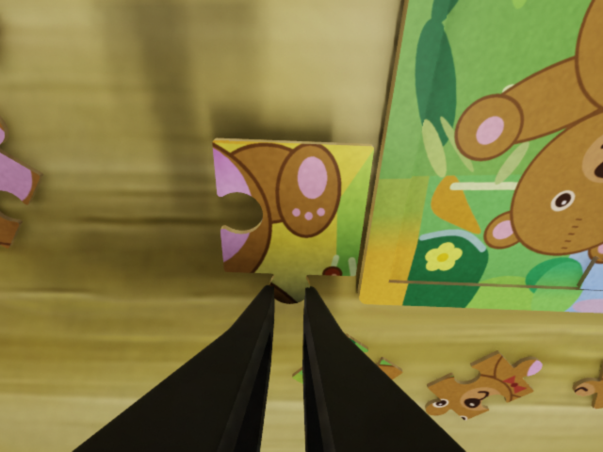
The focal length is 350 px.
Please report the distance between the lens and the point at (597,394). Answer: About 187 mm.
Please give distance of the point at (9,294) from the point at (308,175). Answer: About 156 mm.
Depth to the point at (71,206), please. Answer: About 135 mm.
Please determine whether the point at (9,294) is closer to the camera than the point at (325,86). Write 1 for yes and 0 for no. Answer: 0
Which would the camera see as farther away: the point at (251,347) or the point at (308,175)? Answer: The point at (308,175).
